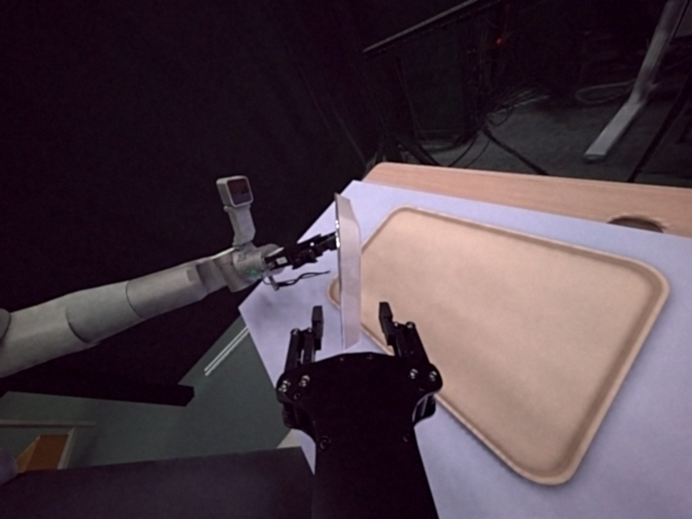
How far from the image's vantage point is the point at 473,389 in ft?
0.825

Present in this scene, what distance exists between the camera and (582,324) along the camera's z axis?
9.35 inches

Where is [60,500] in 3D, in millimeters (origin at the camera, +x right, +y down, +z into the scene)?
(-212, 179, 158)

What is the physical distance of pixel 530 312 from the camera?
26.6 cm

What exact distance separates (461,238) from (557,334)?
0.179m

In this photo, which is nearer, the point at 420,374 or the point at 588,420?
the point at 420,374

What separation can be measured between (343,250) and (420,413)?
0.110 meters

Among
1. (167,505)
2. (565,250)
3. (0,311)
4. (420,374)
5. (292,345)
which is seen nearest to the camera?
(420,374)

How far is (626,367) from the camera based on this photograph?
0.199 m

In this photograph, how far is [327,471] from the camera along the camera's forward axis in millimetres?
83

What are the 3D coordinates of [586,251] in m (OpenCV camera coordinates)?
(0.298, -0.010, 0.265)

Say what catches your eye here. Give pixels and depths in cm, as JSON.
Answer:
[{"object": "white dish", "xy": [347, 285], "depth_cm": 17.6}]

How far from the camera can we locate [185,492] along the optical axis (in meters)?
0.212

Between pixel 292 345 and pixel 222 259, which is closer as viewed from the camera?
pixel 292 345

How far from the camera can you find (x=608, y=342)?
22.1cm

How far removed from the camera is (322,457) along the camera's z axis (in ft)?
0.284

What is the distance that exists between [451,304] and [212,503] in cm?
36.1

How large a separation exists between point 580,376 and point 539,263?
0.137m
